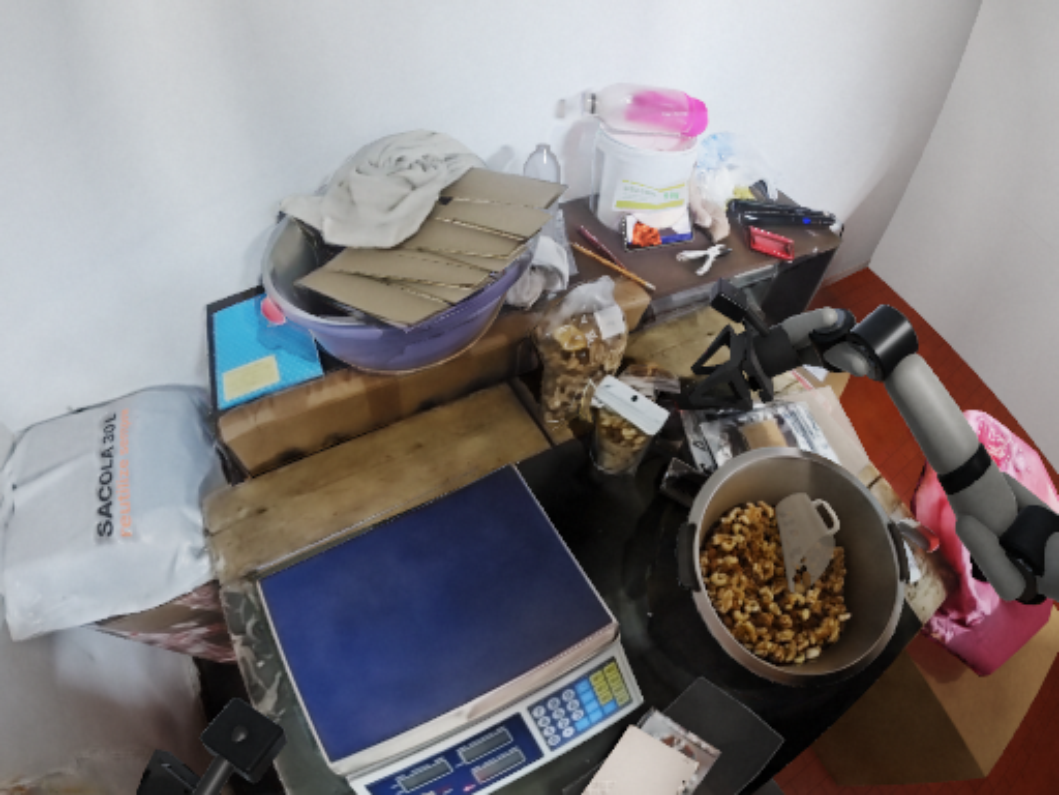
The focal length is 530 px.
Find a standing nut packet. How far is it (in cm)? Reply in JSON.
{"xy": [623, 421], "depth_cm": 67.7}
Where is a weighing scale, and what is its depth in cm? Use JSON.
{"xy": [491, 609], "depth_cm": 50.3}
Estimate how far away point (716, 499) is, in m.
0.60
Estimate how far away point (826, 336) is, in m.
0.49
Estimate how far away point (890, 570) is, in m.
0.52
